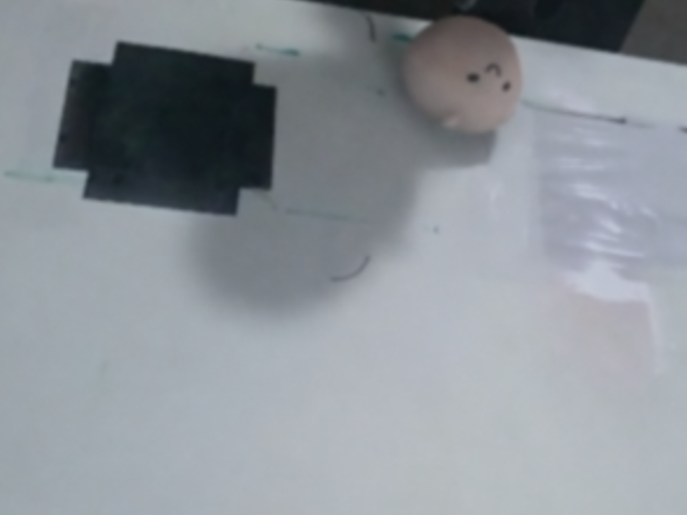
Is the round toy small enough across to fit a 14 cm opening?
yes
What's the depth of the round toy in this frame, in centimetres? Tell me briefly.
Looking through the camera, the round toy is about 107.6 cm away.
